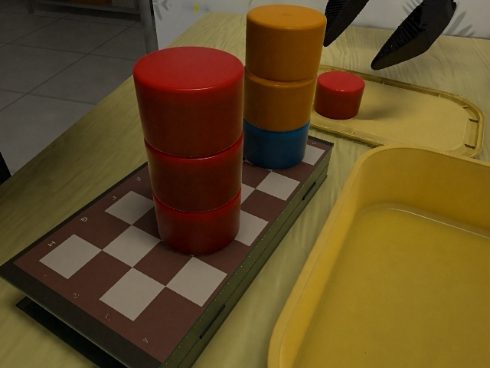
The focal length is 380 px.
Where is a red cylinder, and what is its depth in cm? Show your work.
Location: (208, 237)
Endpoints: (157, 223), (240, 220)
Span in the image = √((240 - 157)² + (223 - 220)²) = 83 px
True span ≈ 5.1 cm
Depth = focal length × true span / span in the image = 380 × 5.1 / 83 = 23.3 cm
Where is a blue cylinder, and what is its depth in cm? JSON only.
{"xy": [262, 149], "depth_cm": 29.3}
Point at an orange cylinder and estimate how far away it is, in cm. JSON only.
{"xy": [292, 110], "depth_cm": 26.9}
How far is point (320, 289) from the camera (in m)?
0.243
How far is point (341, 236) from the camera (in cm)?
27.0
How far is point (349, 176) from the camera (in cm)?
26.5
